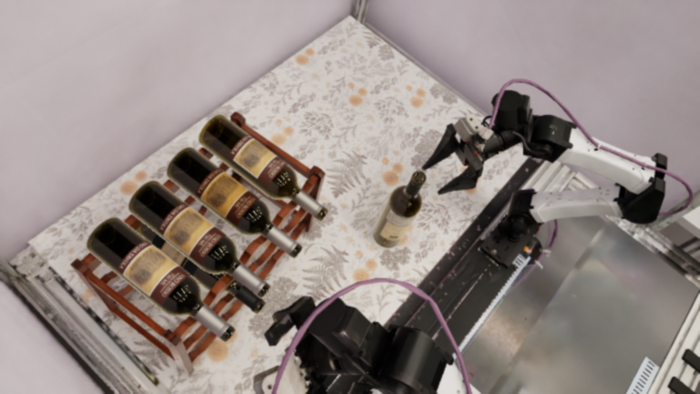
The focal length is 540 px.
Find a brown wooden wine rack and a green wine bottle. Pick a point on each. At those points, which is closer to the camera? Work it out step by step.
Brown wooden wine rack: at (174, 340), depth ≈ 89.1 cm
Green wine bottle: at (395, 222), depth ≈ 121.4 cm
Depths: 89.1 < 121.4
Closer to the camera: brown wooden wine rack
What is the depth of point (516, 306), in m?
1.32
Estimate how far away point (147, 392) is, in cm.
112.0
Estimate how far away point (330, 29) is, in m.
1.66
